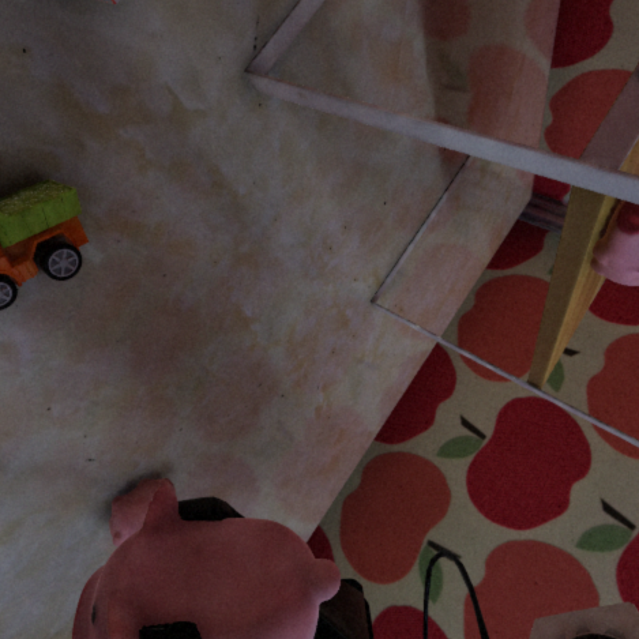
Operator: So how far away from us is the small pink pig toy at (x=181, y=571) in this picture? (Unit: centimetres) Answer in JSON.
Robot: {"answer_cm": 9.1}
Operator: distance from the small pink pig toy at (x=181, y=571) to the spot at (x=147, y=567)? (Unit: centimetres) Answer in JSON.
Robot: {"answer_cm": 0.6}
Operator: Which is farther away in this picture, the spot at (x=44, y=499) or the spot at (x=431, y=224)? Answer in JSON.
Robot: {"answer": "spot at (x=431, y=224)"}
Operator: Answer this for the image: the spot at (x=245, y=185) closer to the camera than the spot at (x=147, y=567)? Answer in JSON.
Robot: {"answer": false}
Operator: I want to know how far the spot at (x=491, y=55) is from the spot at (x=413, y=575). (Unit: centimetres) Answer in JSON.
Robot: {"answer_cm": 64.7}
